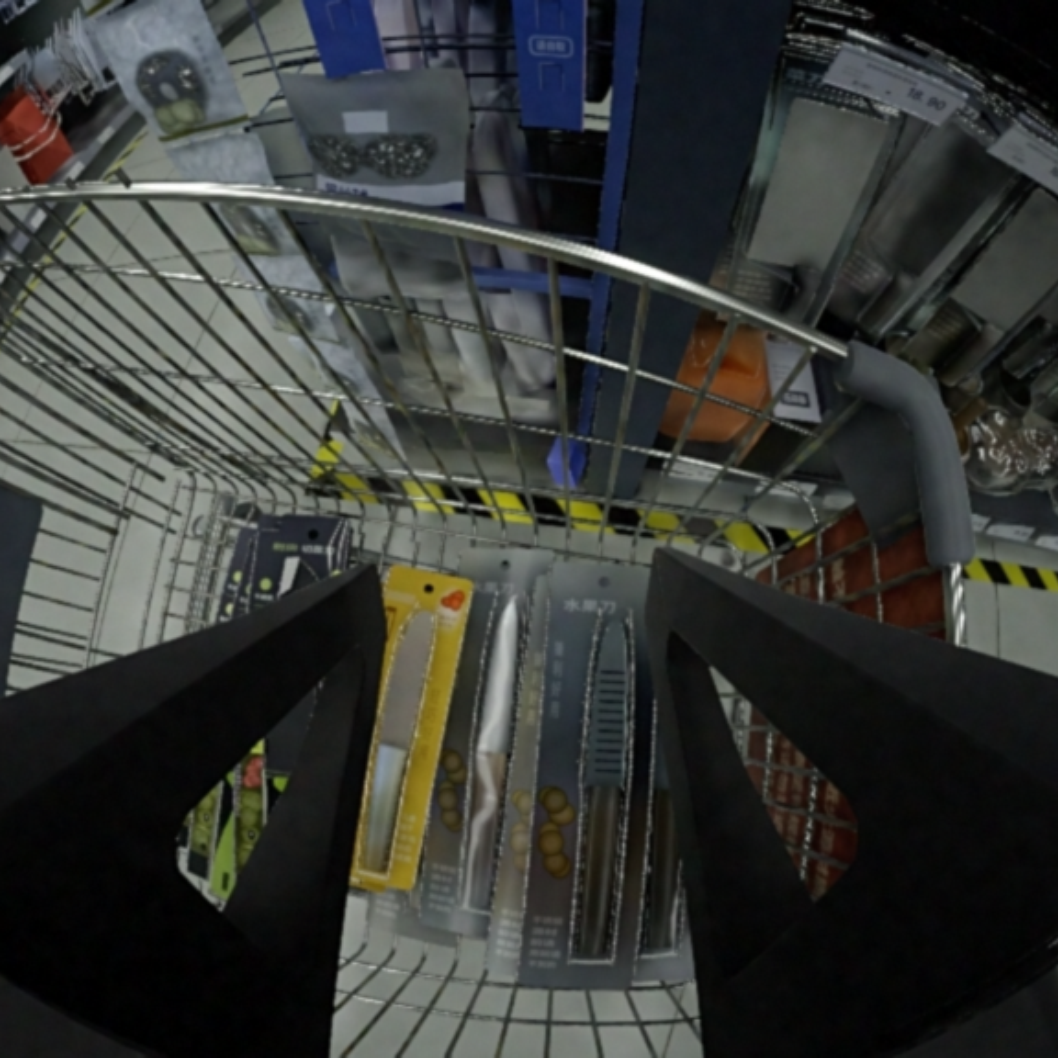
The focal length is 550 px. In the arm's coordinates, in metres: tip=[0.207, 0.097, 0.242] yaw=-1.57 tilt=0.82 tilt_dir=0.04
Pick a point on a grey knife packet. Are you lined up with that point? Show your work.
Grey knife packet: at (474, 737)
Spot straight below the gripper: (538, 674)
Error right in the image ≈ -0.044 m
Error up in the image ≈ -0.044 m
Image right, in the arm's axes = (cos(yaw), sin(yaw)) = (cos(-1.57), sin(-1.57)) = (0.001, -1.000)
Image up, in the arm's axes = (-sin(yaw), cos(yaw)) = (1.000, 0.001)
Move = error right · image right + error up · image up = -0.044 · (0.001, -1.000) + (-0.044) · (1.000, 0.001) = (-0.044, 0.044) m
Goal = tip + move = (0.207, 0.097) + (-0.044, 0.044) = (0.163, 0.141) m
Distance to move = √((-0.044)² + 0.044²) = 0.062 m
Lined up (within 0.02 m)? 0.062 ≥ 0.02, so no
